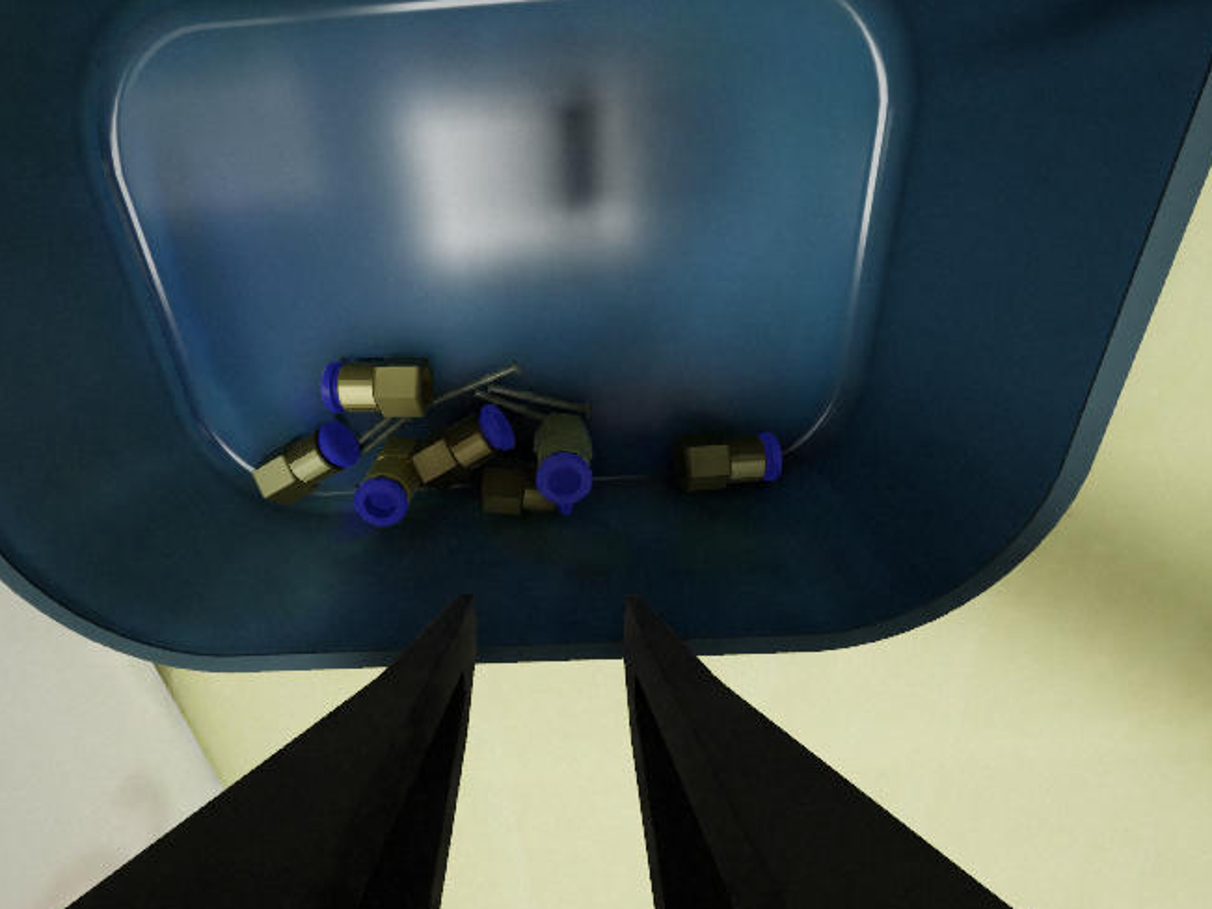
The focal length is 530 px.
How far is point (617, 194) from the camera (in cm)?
14.6
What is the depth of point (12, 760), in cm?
15.6
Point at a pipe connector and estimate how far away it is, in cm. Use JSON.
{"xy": [555, 457], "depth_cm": 14.2}
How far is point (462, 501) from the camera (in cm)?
18.2
